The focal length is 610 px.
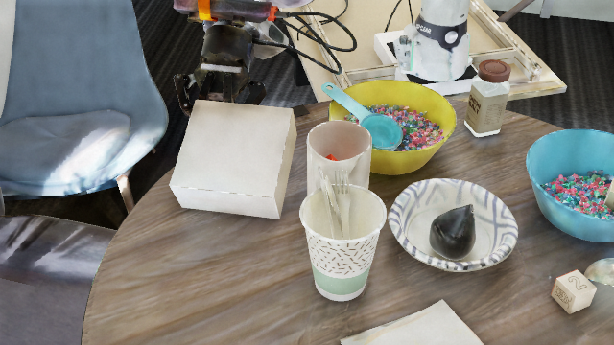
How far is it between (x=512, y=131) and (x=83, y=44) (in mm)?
1685

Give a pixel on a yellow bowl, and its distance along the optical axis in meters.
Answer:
[389,90], 0.916 meters

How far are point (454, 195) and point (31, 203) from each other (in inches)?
76.68

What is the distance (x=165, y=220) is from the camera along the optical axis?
787 millimetres

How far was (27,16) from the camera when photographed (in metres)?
2.109

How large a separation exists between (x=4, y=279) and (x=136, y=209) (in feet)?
2.999

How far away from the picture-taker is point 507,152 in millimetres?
886

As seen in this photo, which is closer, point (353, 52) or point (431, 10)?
point (431, 10)

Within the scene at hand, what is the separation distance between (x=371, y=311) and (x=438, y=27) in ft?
2.961

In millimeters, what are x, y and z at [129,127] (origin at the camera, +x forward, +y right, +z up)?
(2053, -595, 149)

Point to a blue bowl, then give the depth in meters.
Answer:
[586,146], 0.818 meters

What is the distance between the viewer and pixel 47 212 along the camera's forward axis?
226.0cm

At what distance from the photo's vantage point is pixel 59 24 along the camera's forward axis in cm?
213.1

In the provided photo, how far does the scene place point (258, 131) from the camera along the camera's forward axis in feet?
2.562

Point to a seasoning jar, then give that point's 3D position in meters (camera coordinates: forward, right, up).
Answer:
(484, 115), at (0.885, 0.255, 0.082)

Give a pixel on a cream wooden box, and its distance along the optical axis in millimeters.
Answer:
[216,147], 774 millimeters

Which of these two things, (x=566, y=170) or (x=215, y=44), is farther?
(x=215, y=44)

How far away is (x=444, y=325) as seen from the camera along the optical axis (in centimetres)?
64.8

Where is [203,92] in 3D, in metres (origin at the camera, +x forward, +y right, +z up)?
(0.877, -0.147, 0.114)

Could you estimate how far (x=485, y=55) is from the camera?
1.569m

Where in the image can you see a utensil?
[381,137]

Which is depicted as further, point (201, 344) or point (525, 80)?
point (525, 80)
